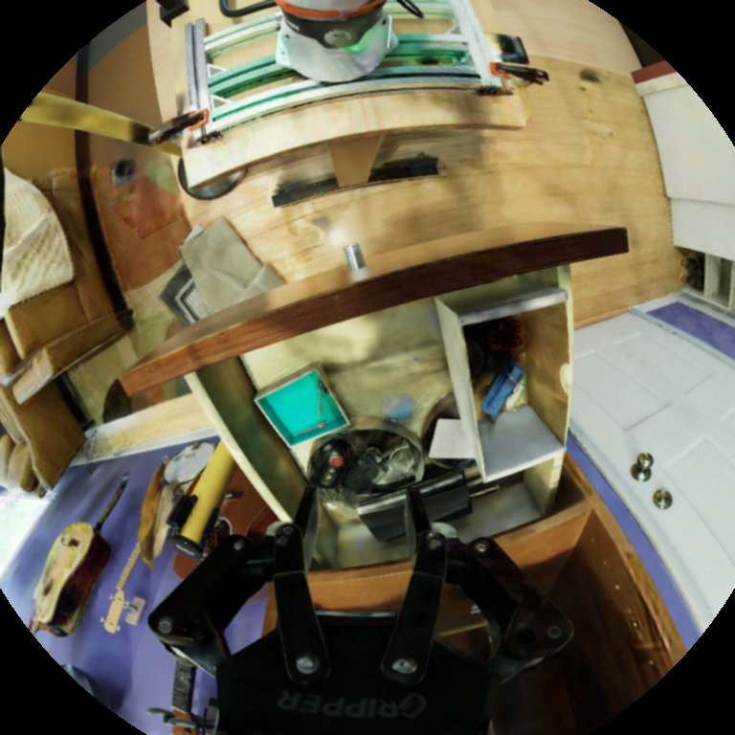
Which is closest to the camera between the small teal box at pixel (293, 402) and the surface at (269, 139)?
small teal box at pixel (293, 402)

Could you check which is nearer to the camera, the surface at (448, 103) or the surface at (413, 184)?
surface at (448, 103)

What's the range from the camera to the surface at (439, 600) in centimeters?
7.1

Depth to the blue paper note at pixel (397, 409), please. [centimeters]
29.7

At what distance from the camera does the surface at (590, 210) appear in centimeters?
102.7

Camera distance of the surface at (578, 112) in centimeters?
79.6

Say the depth of the surface at (554, 207). [centimeters]
103.8

Give the 3D distance separating the surface at (578, 112) and the blue paper note at pixel (397, 409). [centimeters]
173.5

